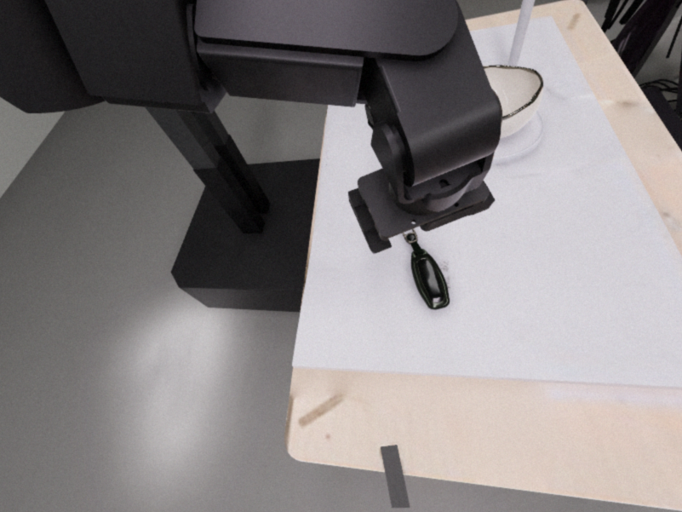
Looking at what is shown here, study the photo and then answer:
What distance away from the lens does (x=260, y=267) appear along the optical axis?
1163mm

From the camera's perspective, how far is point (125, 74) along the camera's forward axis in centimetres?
19.7

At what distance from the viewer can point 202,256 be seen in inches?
48.77

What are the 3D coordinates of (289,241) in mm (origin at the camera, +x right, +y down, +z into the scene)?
(-191, -59, 1195)

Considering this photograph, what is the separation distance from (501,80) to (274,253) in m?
0.844

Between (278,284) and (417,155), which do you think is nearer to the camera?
(417,155)

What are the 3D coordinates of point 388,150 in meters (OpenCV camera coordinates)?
(0.031, -0.070, 0.214)

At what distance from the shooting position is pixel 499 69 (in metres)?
0.587

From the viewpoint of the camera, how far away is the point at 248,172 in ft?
3.688

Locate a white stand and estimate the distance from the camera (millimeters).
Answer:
[520,31], 591 millimeters

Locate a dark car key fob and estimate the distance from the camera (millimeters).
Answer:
(423, 267), 498 millimeters

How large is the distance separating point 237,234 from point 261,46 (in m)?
1.127

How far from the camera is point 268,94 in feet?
0.786

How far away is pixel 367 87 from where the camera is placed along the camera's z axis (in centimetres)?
23.4

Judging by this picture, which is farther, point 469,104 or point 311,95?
point 311,95

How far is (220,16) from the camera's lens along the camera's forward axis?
0.595ft

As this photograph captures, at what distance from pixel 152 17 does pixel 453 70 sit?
0.175 metres

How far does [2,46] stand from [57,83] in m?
0.029

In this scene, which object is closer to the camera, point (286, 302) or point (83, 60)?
point (83, 60)
